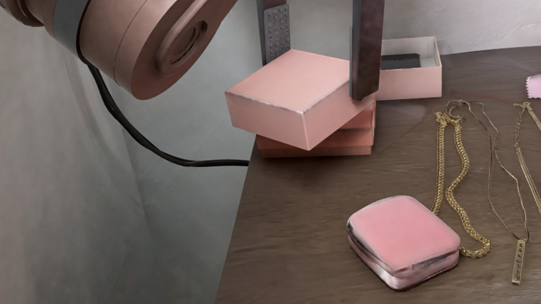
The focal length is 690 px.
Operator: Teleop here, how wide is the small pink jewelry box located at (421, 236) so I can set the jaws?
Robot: 6.3 centimeters
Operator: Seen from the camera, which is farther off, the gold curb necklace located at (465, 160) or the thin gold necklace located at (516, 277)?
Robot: the gold curb necklace
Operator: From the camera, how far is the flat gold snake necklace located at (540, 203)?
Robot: 45.5 centimeters
